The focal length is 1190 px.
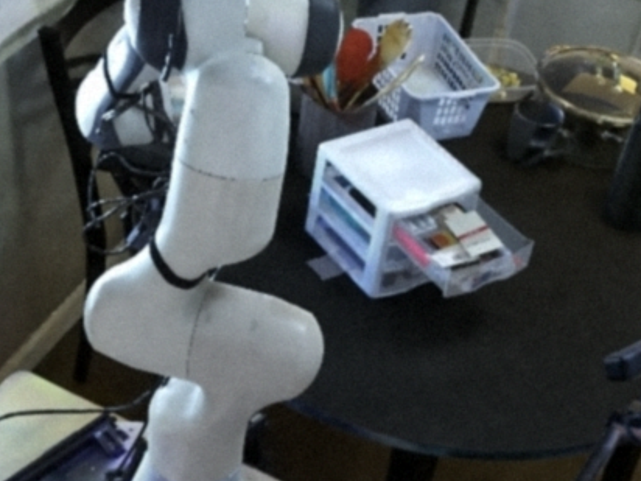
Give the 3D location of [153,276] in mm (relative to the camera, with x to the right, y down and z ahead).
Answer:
(-168, 36, 1191)

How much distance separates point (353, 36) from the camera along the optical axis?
2038 mm

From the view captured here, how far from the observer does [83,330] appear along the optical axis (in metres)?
2.55

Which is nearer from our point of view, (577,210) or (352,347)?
(352,347)

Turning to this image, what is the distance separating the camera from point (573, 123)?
215.1cm

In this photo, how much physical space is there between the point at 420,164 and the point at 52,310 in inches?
45.75

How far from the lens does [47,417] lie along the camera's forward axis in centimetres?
163.0

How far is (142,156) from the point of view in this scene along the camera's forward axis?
1.65m

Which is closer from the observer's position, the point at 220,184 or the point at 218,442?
the point at 220,184

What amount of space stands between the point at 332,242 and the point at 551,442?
497 mm

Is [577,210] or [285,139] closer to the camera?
[285,139]

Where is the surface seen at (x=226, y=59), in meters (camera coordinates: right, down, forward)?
(-0.089, -0.171, 1.128)

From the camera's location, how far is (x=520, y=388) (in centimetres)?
174.0

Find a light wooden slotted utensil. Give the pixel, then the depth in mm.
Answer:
[392,50], 2021 mm

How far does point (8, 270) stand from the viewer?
7.960ft

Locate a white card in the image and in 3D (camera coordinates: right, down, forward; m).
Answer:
[470, 235], at (0.224, -0.007, 1.777)

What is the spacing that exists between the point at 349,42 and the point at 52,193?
2.612 ft

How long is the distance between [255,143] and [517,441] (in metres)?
0.73

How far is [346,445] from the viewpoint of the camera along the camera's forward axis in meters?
2.61
